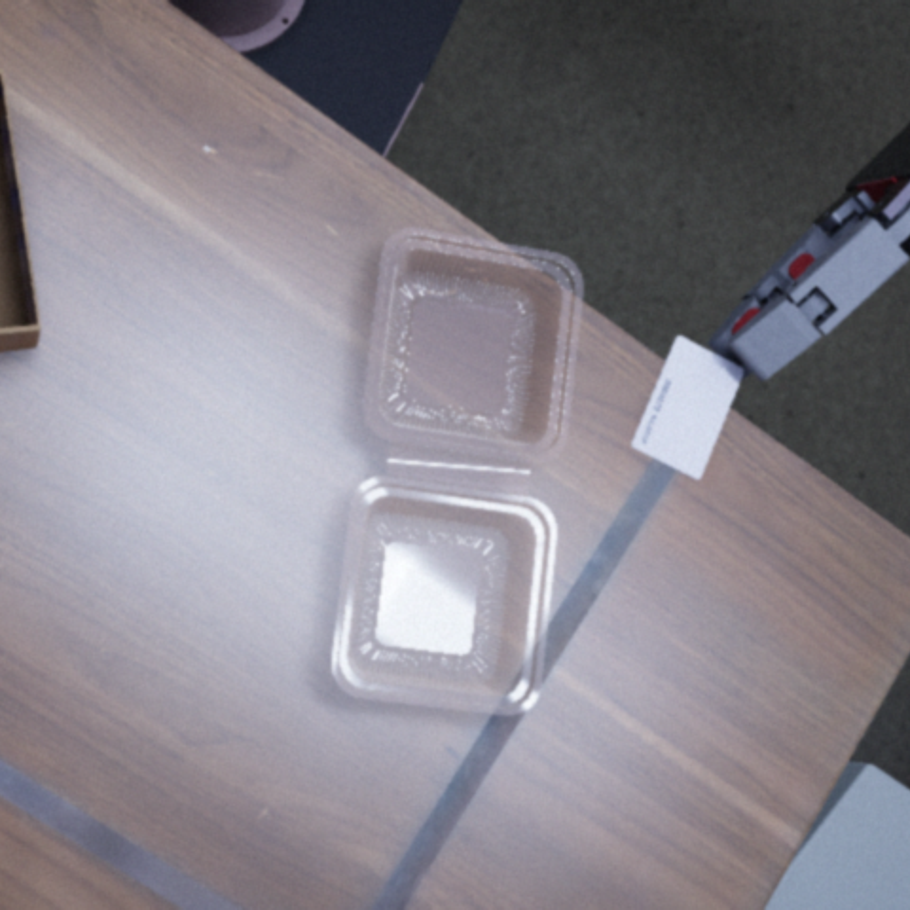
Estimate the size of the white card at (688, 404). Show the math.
Physical size ~ 8.5 cm
Opposite edges: (664, 464), (711, 352)
Size in pixels = sqrt((711 - 664)**2 + (464 - 352)**2) = 121 px
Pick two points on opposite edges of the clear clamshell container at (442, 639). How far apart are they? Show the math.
Physical size ~ 29.9 cm
Opposite edges: (432, 706), (487, 240)
Size in pixels = sqrt((487 - 432)**2 + (706 - 240)**2) = 469 px
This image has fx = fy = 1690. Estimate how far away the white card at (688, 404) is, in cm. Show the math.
Distance = focal length * physical size / size in pixels = 1690 * 8.5 / 121 = 118.7 cm
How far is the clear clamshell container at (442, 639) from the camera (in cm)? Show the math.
Distance = focal length * physical size / size in pixels = 1690 * 29.9 / 469 = 107.7 cm
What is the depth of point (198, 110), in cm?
109.8
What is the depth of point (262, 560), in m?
1.074
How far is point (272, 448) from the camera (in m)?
1.084
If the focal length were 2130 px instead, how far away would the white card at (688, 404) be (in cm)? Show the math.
Distance = focal length * physical size / size in pixels = 2130 * 8.5 / 121 = 149.6 cm
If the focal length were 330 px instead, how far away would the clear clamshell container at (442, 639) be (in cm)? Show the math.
Distance = focal length * physical size / size in pixels = 330 * 29.9 / 469 = 21.0 cm
